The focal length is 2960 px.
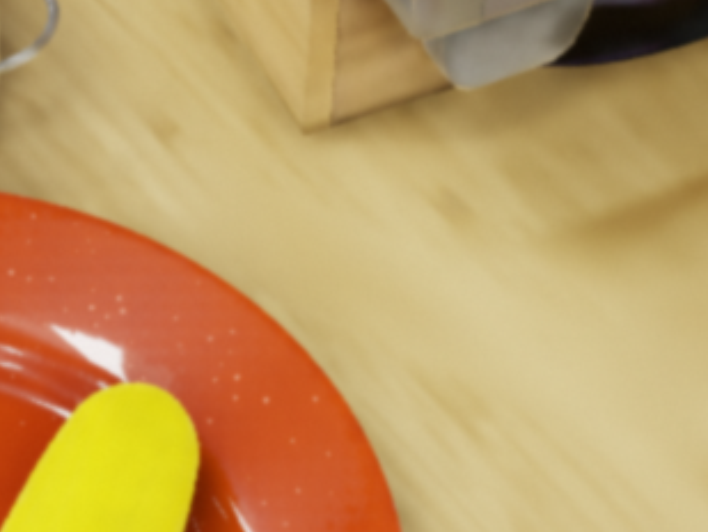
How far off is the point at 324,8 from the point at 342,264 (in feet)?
0.226

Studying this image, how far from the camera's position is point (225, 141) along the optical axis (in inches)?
32.40

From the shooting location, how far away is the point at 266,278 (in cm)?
79.1

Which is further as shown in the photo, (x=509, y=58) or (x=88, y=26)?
(x=88, y=26)

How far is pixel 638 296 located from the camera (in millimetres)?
794

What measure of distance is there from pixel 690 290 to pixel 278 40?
13.3 cm

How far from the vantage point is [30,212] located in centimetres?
76.9

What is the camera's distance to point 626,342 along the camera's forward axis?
2.569 feet

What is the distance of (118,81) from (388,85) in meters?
0.077

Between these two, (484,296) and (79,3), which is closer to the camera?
(484,296)

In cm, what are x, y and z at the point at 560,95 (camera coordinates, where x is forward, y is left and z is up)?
(84.2, -5.8, 4.8)

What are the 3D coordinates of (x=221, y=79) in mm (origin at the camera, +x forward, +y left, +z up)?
(839, 38, 53)

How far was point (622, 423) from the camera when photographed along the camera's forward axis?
76.5 cm

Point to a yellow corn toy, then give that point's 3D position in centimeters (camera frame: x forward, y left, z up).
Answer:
[129,503], at (68.8, 5.2, -5.5)

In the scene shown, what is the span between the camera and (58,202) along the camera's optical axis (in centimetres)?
80.4

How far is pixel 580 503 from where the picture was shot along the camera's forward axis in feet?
2.453

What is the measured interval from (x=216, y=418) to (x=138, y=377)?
0.96 inches
